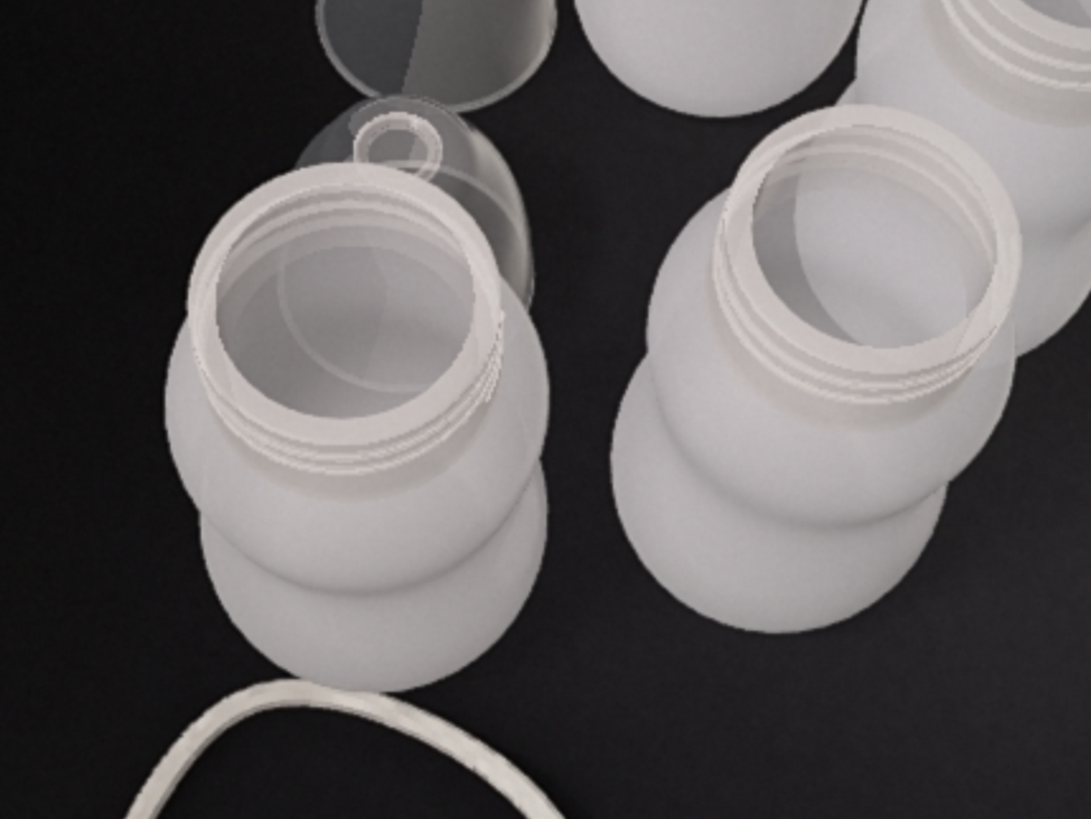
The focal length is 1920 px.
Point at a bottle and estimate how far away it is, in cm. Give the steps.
Pixel: (782, 461)
Endpoints: (658, 274), (971, 457)
Apparent size = sqrt((971 - 658)^2 + (457 - 274)^2) = 363 px
Actual size ≈ 4.8 cm
Depth = focal length * actual size / apparent size = 1920 * 4.8 / 363 = 25.4 cm
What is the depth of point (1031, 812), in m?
0.306
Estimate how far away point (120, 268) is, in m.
0.336
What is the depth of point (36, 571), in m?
0.312
